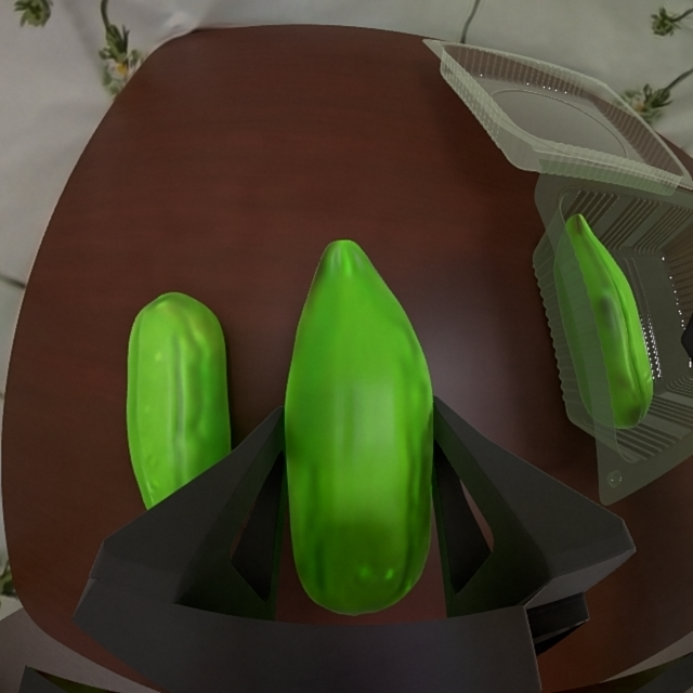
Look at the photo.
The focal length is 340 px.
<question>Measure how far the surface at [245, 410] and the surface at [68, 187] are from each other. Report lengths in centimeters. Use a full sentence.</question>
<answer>Measured point to point, the surface at [245, 410] and the surface at [68, 187] are 24.3 centimeters apart.</answer>
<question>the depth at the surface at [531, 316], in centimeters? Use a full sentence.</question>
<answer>The surface at [531, 316] is at a depth of 18.6 centimeters.</answer>
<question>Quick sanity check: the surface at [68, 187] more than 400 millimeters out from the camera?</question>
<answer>no</answer>
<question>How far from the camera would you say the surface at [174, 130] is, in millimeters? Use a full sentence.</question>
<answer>The surface at [174, 130] is at a depth of 205 millimeters.</answer>
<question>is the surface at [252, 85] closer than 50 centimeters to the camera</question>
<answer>yes</answer>
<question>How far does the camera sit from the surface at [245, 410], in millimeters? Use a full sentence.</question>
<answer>The surface at [245, 410] has a depth from the camera of 171 millimeters.</answer>
